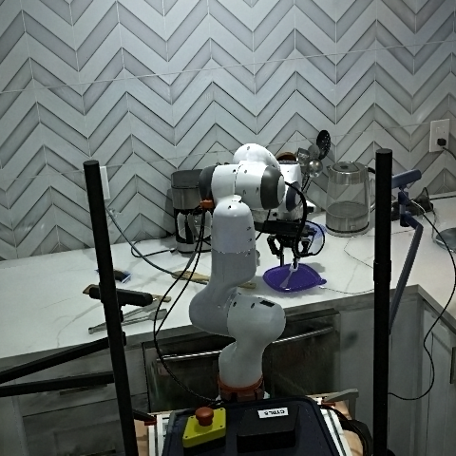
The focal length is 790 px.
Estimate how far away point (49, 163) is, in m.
2.680
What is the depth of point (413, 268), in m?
2.542
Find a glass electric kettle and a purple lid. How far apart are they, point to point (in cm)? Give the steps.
Glass electric kettle: pixel (346, 179), depth ~ 270.7 cm
Purple lid: pixel (300, 283), depth ~ 249.3 cm
Offset across the image ~ 38.8 cm
Depth offset = 270.7 - 249.3 = 21.4 cm
Total distance = sqrt(offset across the image**2 + depth offset**2) = sqrt(38.8**2 + 21.4**2) = 44.3 cm
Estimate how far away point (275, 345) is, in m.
2.371
